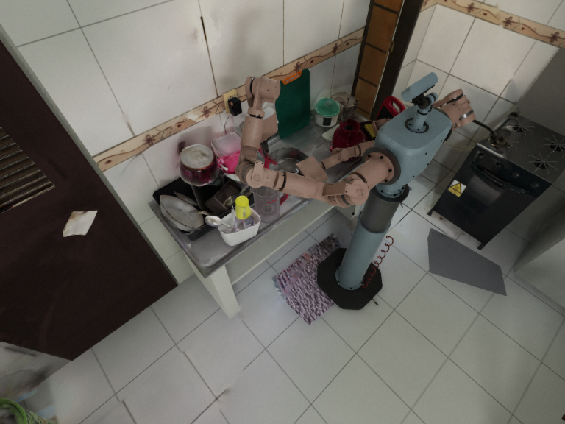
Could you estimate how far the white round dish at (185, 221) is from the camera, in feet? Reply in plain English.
The distance between the camera and the white round dish at (185, 221) comes out to 5.0 ft.

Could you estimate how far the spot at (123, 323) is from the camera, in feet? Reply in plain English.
The distance between the camera and the spot at (123, 323) comes out to 7.1 ft.

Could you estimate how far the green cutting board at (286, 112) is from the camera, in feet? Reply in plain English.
The distance between the camera and the green cutting board at (286, 112) comes out to 6.1 ft.

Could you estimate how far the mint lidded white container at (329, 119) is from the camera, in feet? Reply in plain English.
The distance between the camera and the mint lidded white container at (329, 119) comes out to 6.5 ft.

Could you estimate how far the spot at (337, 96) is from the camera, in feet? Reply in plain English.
The distance between the camera and the spot at (337, 96) comes out to 6.9 ft.

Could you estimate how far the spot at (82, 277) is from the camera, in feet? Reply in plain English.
The distance between the camera and the spot at (82, 277) comes out to 5.3 ft.

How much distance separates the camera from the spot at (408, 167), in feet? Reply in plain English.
Measured from the camera, the spot at (408, 167) is 3.8 ft away.

